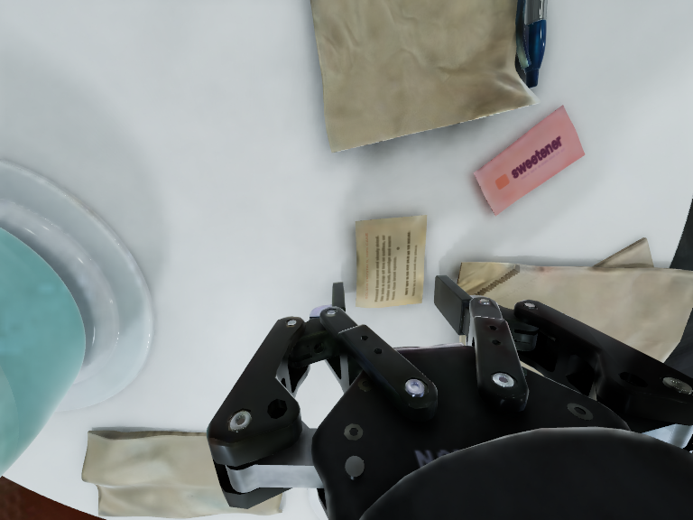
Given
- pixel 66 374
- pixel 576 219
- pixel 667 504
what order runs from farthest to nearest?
1. pixel 576 219
2. pixel 66 374
3. pixel 667 504

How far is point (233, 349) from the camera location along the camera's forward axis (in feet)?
0.61

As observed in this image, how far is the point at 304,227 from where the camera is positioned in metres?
0.16

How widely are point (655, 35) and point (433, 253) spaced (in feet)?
0.55

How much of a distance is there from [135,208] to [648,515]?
0.22 m

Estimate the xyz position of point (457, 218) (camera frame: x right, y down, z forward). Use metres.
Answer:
(0.073, -0.028, 0.163)

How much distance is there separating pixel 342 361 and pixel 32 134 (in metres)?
0.21

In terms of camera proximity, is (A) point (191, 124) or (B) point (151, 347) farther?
(B) point (151, 347)

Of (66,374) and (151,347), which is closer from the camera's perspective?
(66,374)

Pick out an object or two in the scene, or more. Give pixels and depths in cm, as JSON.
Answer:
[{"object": "pink packet", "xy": [562, 147], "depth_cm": 14.9}, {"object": "pen", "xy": [527, 56], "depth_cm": 13.0}, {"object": "brown sugar packet", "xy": [380, 245], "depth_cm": 15.8}, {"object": "brown paper", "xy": [632, 256], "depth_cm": 17.1}]

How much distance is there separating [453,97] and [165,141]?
16.3 cm

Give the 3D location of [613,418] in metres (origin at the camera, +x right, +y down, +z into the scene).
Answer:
(0.070, 0.042, 0.065)

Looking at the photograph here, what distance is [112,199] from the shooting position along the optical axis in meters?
0.15

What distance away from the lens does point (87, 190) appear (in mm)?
150

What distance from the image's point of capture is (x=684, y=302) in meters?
0.18

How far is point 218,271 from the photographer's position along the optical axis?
16.8cm

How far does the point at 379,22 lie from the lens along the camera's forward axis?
12.4 cm

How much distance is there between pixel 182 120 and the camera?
0.14 meters
